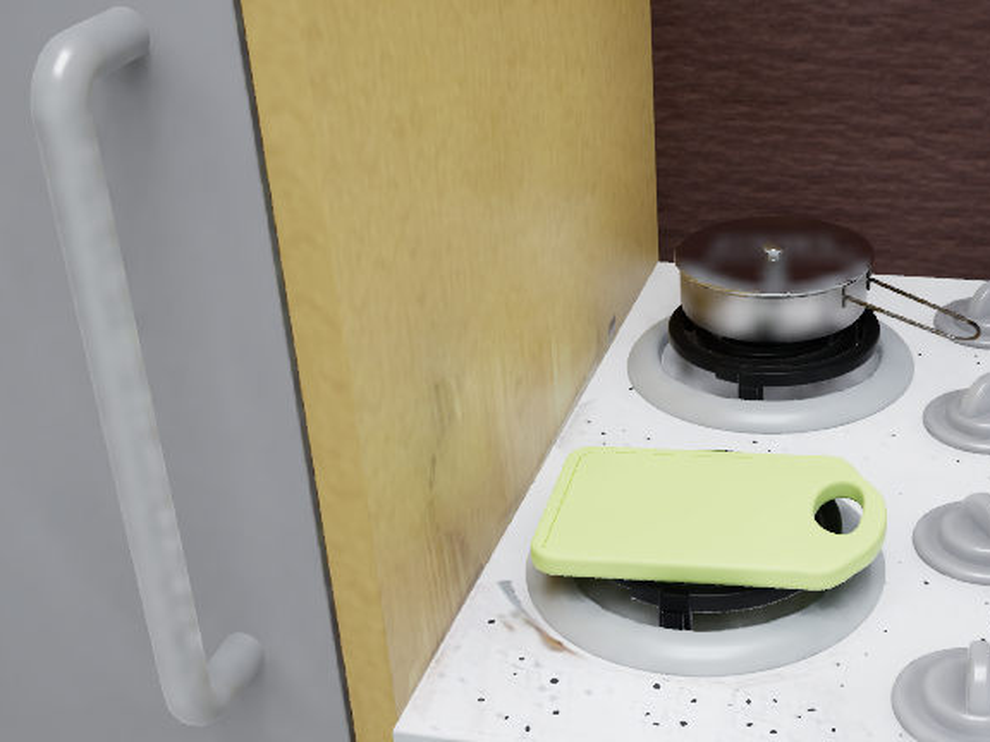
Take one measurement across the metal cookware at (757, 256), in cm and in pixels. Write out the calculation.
Actual size ≈ 9.0 cm
Opposite edges: (673, 256), (874, 256)
Apparent size = 874 − 673 = 201 px
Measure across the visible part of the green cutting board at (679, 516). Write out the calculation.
Actual size ≈ 11.9 cm
Opposite edges: (543, 511), (886, 525)
Apparent size = √((886 − 543)² + (525 − 511)²) = 343 px
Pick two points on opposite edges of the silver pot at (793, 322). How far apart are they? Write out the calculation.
Actual size ≈ 11.1 cm
Opposite edges: (682, 307), (936, 304)
Apparent size = √((936 − 682)² + (307 − 304)²) = 254 px
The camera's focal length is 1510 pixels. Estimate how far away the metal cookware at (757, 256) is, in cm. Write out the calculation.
Distance = focal length × actual size / apparent size = 1510 × 9.0 / 201 = 67.6 cm
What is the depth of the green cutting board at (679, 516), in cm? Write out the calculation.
Distance = focal length × actual size / apparent size = 1510 × 11.9 / 343 = 52.4 cm
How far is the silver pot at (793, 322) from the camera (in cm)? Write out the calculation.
Distance = focal length × actual size / apparent size = 1510 × 11.1 / 254 = 66.0 cm
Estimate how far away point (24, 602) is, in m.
0.50
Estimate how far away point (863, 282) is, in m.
0.67
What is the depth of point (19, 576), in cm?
49.4
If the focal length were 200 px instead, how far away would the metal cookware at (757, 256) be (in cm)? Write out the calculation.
Distance = focal length × actual size / apparent size = 200 × 9.0 / 201 = 9.0 cm
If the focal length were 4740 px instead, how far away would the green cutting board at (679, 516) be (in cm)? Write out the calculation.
Distance = focal length × actual size / apparent size = 4740 × 11.9 / 343 = 164.4 cm
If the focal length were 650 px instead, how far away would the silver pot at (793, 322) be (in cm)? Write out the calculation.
Distance = focal length × actual size / apparent size = 650 × 11.1 / 254 = 28.4 cm
